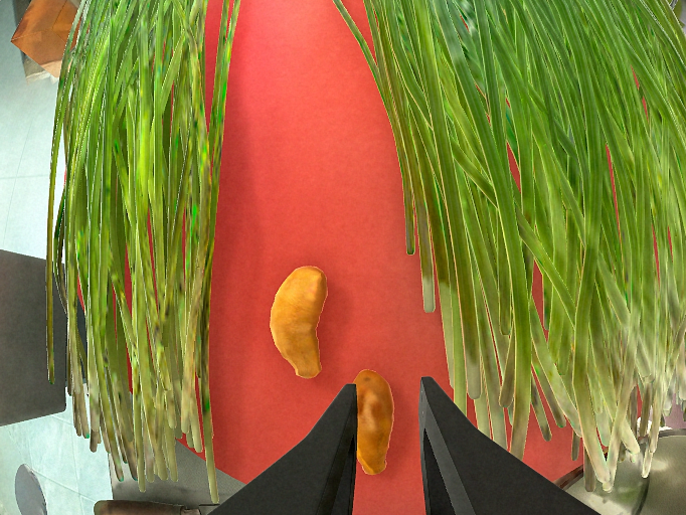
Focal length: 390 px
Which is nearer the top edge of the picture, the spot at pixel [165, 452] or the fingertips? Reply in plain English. The fingertips are nearer the top of the picture than the spot at pixel [165, 452].
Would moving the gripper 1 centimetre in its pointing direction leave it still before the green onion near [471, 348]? yes
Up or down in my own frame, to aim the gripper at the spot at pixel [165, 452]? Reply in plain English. For pointing at the spot at pixel [165, 452], the required vertical shift in the end effector's frame is down.
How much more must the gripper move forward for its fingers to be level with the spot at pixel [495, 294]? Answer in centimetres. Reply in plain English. The remaining forward travel before the fingers are even with the spot at pixel [495, 294] is 5.0 centimetres.
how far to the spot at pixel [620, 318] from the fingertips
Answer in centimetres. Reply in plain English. Right now, the spot at pixel [620, 318] is 10.5 centimetres from the gripper tips.
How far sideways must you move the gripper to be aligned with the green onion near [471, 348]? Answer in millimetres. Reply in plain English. To line the gripper up with the green onion near [471, 348], it needs to move 30 millimetres right.
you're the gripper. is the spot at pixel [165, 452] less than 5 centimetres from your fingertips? no
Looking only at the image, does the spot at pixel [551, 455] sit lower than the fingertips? Yes.
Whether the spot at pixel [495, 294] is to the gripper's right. yes
